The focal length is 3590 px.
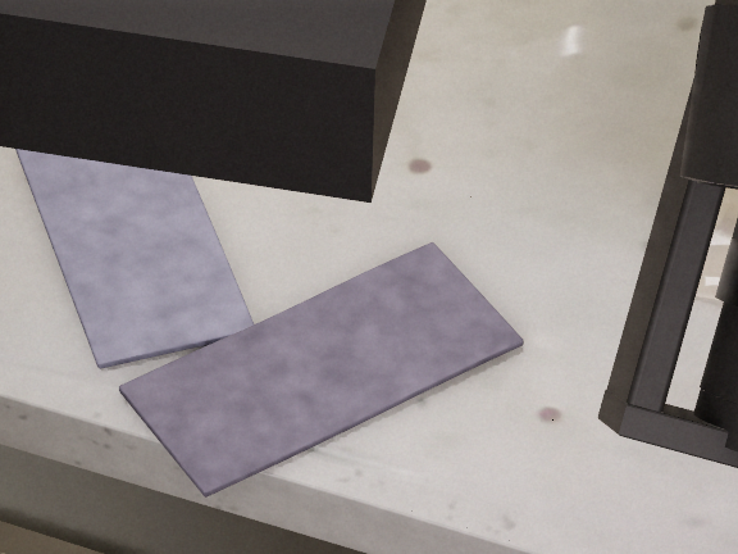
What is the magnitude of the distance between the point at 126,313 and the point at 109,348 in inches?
0.55

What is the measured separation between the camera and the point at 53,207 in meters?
1.056

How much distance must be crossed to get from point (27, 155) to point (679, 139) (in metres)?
0.355

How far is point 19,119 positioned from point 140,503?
54.3cm

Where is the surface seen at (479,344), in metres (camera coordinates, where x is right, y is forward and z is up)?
(0.032, 1.021, -0.019)

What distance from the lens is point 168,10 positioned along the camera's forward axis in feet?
1.593

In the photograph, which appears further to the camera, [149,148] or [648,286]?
[648,286]

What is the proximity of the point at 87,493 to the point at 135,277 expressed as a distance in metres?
0.064

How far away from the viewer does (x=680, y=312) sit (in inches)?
29.06

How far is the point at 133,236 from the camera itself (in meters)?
1.048

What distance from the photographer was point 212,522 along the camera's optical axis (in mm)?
1028

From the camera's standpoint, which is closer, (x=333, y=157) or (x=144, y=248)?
(x=333, y=157)

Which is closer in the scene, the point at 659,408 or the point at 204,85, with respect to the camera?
the point at 204,85

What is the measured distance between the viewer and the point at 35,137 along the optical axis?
0.500m

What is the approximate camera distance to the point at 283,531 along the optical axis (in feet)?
3.343

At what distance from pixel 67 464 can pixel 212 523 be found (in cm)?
4.5

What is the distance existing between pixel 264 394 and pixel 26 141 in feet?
1.669

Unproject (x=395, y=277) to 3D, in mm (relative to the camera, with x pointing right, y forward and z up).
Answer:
(8, 1039, 0)

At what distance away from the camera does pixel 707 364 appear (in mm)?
756

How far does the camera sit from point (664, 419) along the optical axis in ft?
2.424

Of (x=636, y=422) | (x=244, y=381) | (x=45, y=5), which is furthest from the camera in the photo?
(x=244, y=381)

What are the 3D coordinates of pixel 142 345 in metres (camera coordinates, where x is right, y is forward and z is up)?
(-0.064, 1.019, -0.019)

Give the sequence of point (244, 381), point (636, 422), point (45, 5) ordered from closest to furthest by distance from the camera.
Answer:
point (45, 5)
point (636, 422)
point (244, 381)
